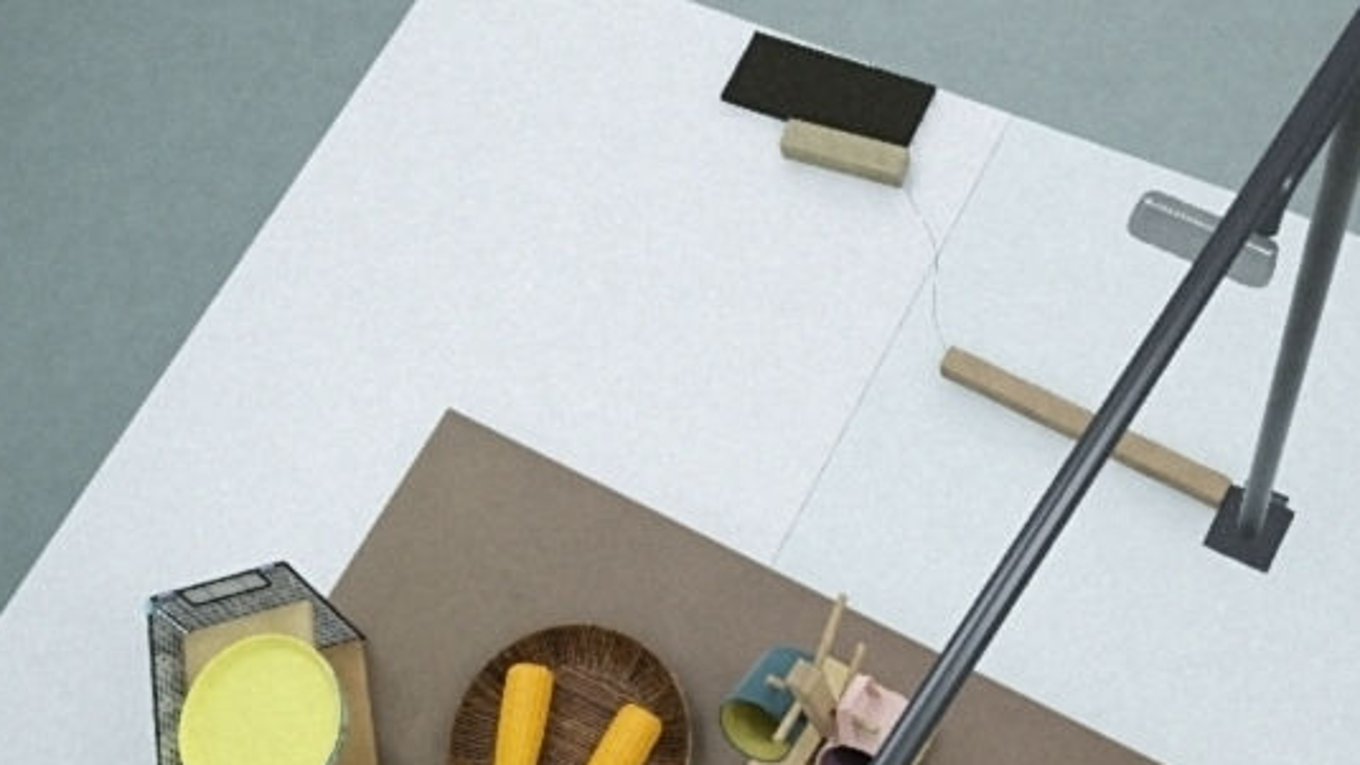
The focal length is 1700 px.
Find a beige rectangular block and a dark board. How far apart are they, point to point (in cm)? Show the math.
Beige rectangular block: pixel (824, 148), depth ≈ 212.1 cm
Dark board: pixel (875, 110), depth ≈ 215.8 cm
Offset in the image plane ≈ 8.5 cm
Depth offset = 215.8 − 212.1 = 3.7 cm
Distance = √(offset in the image plane² + depth offset²) = √(8.5² + 3.7²) = 9.3 cm
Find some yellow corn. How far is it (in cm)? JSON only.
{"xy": [626, 748], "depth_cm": 182.8}
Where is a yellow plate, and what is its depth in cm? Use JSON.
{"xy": [273, 712], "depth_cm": 177.9}
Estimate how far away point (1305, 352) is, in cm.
138.2
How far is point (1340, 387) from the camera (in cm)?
191.6
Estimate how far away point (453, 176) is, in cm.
224.4
